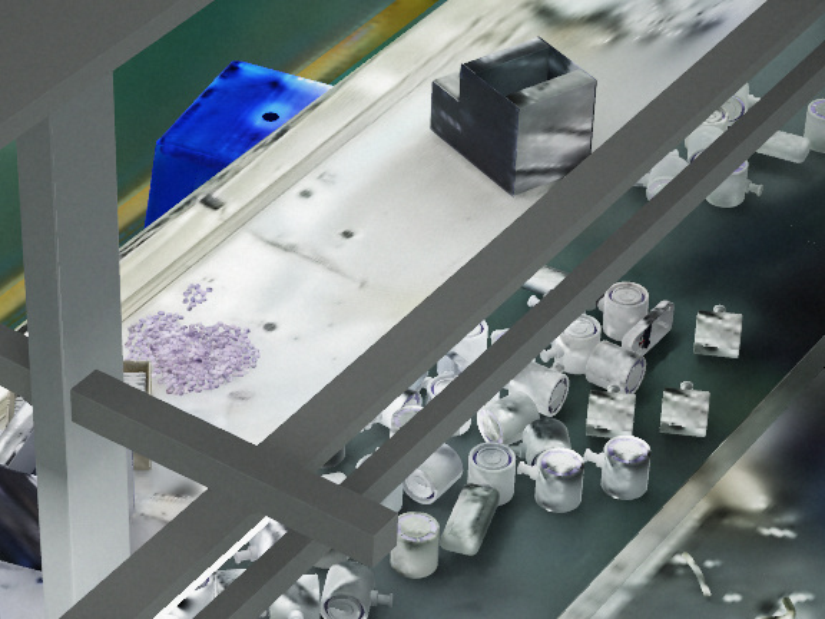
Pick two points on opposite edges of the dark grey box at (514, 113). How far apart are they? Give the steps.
Physical size ≈ 18.4 cm
Opposite edges: (473, 164), (563, 54)
Size in pixels = √((563 − 473)² + (164 − 54)²) = 142 px
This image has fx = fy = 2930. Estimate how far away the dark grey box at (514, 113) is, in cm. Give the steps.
Distance = focal length × physical size ÷ size in pixels = 2930 × 18.4 ÷ 142 = 379.7 cm
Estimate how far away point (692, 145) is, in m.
3.824
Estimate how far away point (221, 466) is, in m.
2.005
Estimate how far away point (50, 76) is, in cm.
184.7
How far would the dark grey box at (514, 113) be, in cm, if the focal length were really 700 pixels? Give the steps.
Distance = focal length × physical size ÷ size in pixels = 700 × 18.4 ÷ 142 = 90.7 cm
